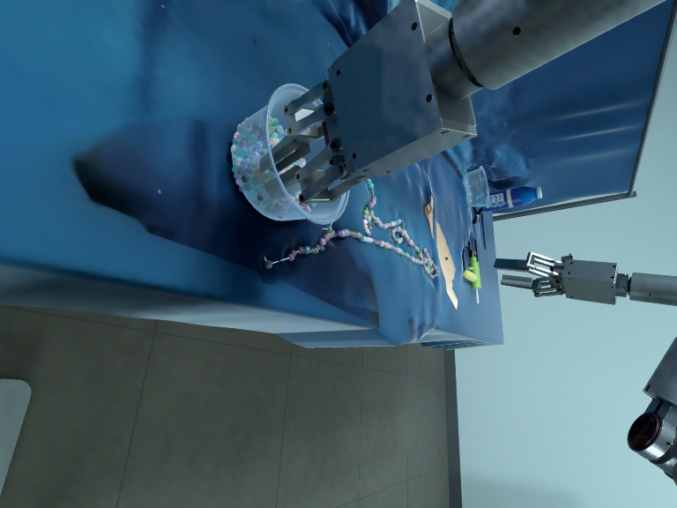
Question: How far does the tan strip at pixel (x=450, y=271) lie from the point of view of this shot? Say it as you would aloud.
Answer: ninety-eight centimetres

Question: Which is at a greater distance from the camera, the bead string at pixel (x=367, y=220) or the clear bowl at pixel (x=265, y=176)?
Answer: the bead string

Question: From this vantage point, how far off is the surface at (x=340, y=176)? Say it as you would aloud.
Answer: twenty-eight centimetres

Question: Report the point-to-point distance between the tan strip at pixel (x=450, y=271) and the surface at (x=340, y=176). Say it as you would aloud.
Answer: seventy-six centimetres

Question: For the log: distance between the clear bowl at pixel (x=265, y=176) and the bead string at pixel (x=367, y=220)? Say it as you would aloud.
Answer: twenty-nine centimetres

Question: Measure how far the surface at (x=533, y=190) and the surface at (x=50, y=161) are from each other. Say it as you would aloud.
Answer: one hundred thirty-six centimetres

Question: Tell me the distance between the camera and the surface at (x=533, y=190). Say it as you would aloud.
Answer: one hundred twenty-nine centimetres

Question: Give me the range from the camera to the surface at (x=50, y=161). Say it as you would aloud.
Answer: twenty-four centimetres

